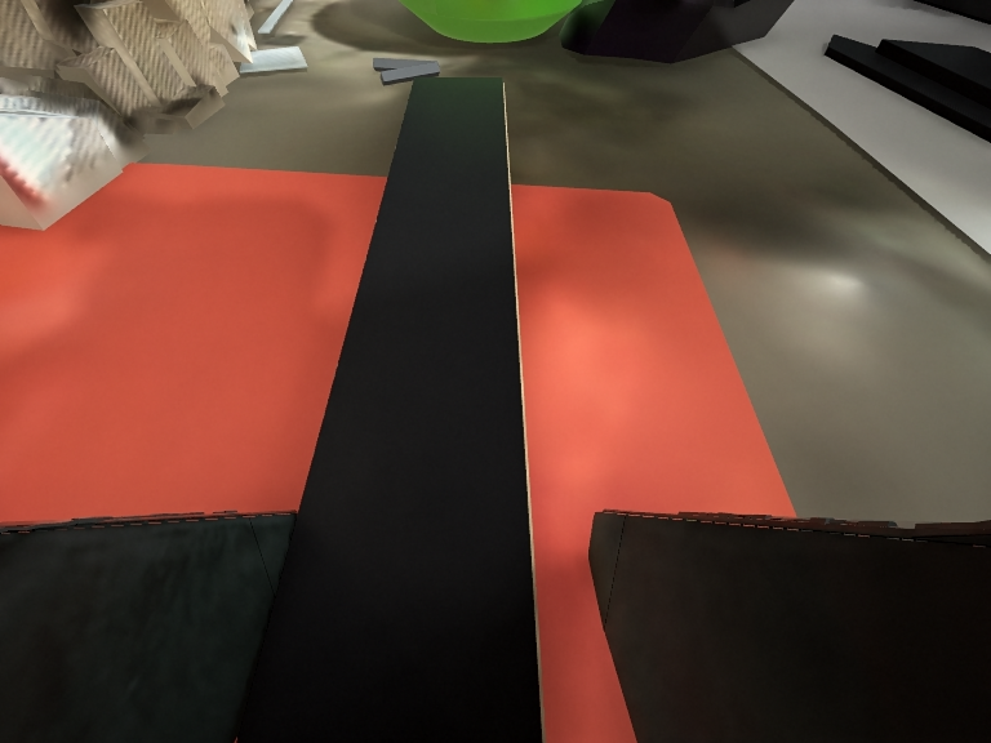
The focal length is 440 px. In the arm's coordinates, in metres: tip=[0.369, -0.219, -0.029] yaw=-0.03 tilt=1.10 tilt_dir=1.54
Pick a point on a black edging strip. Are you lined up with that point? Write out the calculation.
Black edging strip: at (890, 65)
Going straight down, the gripper lands at: (453, 526)
Gap right in the image ≈ 0.218 m
Gap up in the image ≈ 0.244 m
Image right, in the arm's axes = (cos(yaw), sin(yaw)) = (cos(-0.03), sin(-0.03)) = (1.000, -0.030)
Image up, in the arm's axes = (-sin(yaw), cos(yaw)) = (0.030, 1.000)
Move = gap right · image right + gap up · image up = 0.218 · (1.000, -0.030) + 0.244 · (0.030, 1.000) = (0.225, 0.237) m
New position = tip + move = (0.369, -0.219) + (0.225, 0.237) = (0.594, 0.018) m
Length of the move = √(0.225² + 0.237²) = 0.327 m
Lined up (within 0.02 m)? 0.327 ≥ 0.02, so no
